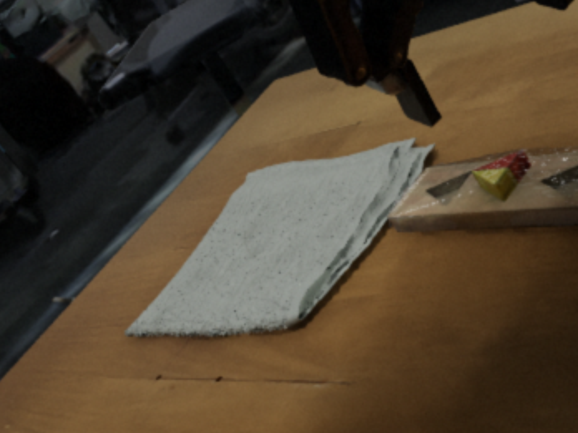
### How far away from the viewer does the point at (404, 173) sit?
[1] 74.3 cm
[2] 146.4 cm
[1] 74.3 cm

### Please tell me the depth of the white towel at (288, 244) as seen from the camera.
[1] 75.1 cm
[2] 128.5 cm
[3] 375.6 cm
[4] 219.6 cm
[1] 75.1 cm

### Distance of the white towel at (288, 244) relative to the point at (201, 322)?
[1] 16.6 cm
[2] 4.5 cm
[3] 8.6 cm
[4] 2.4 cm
[3] 8.6 cm

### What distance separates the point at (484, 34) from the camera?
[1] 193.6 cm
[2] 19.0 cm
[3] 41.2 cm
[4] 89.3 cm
[4] 89.3 cm

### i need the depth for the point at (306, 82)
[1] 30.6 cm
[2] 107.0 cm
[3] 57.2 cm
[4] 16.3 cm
[2] 107.0 cm

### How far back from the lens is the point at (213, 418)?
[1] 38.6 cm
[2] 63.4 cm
[2] 63.4 cm

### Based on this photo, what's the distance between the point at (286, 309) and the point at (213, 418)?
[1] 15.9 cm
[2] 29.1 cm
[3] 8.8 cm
[3] 8.8 cm

